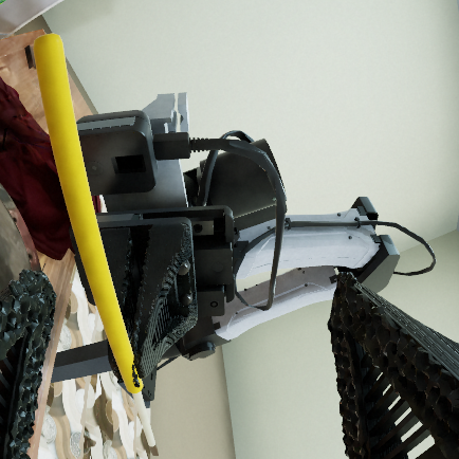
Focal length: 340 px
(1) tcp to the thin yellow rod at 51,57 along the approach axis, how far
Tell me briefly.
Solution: Roughly 1.0 centimetres ahead of the tips.
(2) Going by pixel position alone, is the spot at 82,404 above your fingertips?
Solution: No.
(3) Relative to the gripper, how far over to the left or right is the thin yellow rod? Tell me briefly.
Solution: Should be 3.5 centimetres to the left.
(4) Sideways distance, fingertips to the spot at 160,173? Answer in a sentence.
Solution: I'd say 2.1 centimetres to the left.
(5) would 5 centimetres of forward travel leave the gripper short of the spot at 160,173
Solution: yes
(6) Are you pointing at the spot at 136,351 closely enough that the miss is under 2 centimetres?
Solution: no
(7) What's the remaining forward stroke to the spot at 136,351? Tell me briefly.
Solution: Estimated 0.8 centimetres.
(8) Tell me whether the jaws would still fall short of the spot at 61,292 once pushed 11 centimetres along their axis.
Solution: yes
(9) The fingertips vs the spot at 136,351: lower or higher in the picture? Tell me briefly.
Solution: In the picture, the fingertips appear higher than the spot at 136,351.
